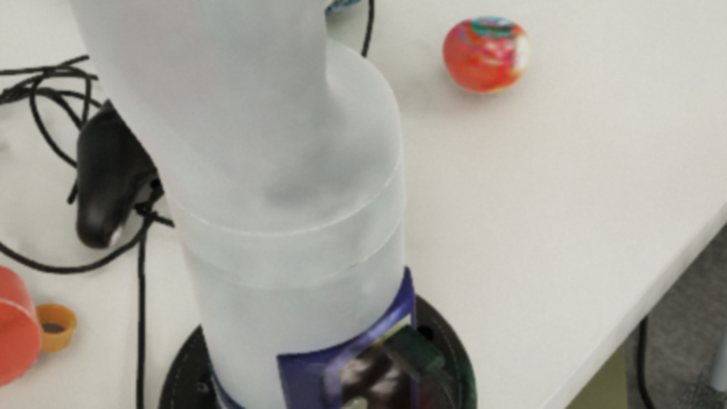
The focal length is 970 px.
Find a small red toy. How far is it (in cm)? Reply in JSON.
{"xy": [507, 51], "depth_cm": 65.5}
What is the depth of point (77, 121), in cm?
64.7
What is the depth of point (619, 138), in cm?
65.3
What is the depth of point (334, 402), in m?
0.401
